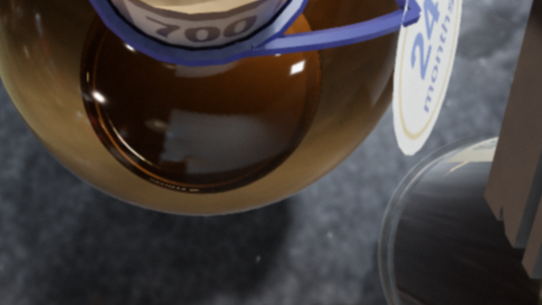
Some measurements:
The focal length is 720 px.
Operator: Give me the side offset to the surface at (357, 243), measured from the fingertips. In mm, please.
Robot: 65 mm to the right
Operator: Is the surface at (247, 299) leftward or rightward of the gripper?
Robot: right
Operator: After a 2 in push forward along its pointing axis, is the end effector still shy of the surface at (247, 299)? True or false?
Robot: true
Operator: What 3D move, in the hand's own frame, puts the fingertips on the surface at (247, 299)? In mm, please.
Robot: 22 mm to the right / 177 mm down / 150 mm forward
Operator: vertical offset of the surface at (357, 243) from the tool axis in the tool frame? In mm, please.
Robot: 158 mm down
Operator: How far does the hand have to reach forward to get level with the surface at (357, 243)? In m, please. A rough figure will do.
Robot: ~0.16 m
